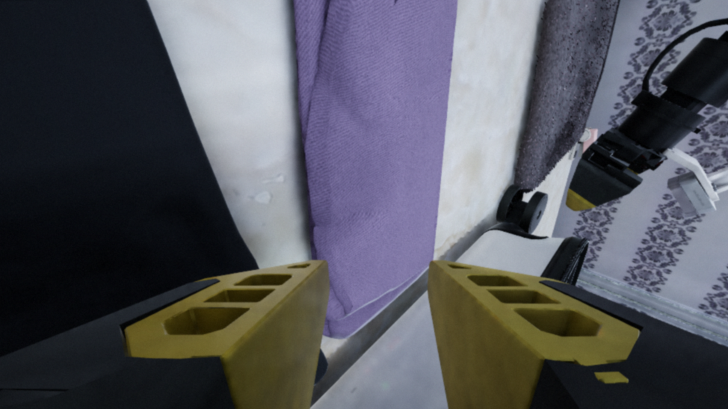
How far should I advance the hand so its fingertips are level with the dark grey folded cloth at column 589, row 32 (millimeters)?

The forward offset of the dark grey folded cloth at column 589, row 32 from the gripper's fingertips along the tool axis is 304 millimeters.

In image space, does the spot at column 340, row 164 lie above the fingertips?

Yes.

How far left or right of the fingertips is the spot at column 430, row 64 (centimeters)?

The left/right displacement of the spot at column 430, row 64 relative to the tool tip is 3.4 centimeters to the right.

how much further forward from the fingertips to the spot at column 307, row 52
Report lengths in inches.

Counting only the direction the gripper points, the spot at column 307, row 52 is ahead of the jaw tips by 2.2 inches.

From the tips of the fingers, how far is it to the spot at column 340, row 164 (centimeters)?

Distance from the claw tips to the spot at column 340, row 164 is estimated at 7.0 centimeters.

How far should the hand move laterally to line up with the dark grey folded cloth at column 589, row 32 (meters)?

The lateral offset of the dark grey folded cloth at column 589, row 32 from the gripper fingertips is 0.255 meters to the right.

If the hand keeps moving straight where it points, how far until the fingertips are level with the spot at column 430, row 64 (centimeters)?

Counting only the direction the gripper points, the spot at column 430, row 64 is ahead of the jaw tips by 11.2 centimeters.

